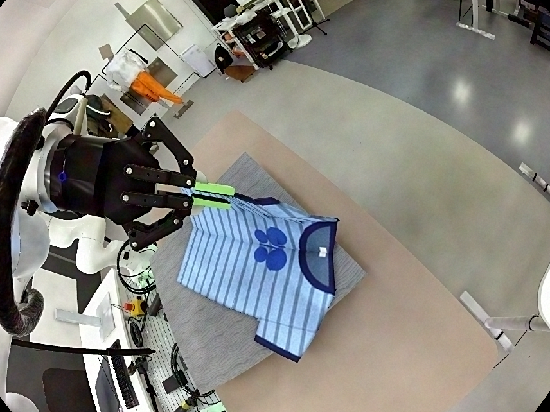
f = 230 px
Input: what depth is the board at (x=216, y=357) at
[A] 181.6 cm [B] 41.9 cm [C] 87.3 cm [D] 20.2 cm
Output: [B] 41.9 cm
Input: Let me know the depth of the point at (x=459, y=159).
[A] 68.1 cm [B] 117.0 cm [C] 200.8 cm [D] 344.9 cm
Output: [B] 117.0 cm
Input: Give the depth of the point at (x=269, y=211) relative to the camera.
[A] 28.5 cm [B] 41.4 cm
Output: [A] 28.5 cm
Input: checking depth order, the point at (x=115, y=389) or the point at (x=179, y=259) nearer the camera?
[A] the point at (x=115, y=389) [B] the point at (x=179, y=259)
Output: [B] the point at (x=179, y=259)
